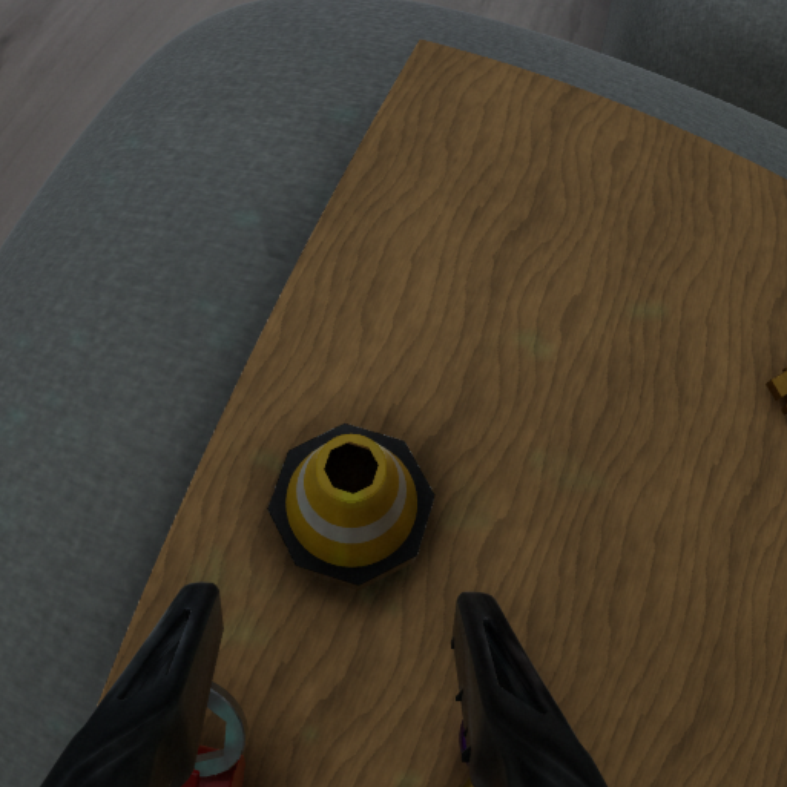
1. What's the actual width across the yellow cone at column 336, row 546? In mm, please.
33 millimeters
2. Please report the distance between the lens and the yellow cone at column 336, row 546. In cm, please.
13.6 centimeters
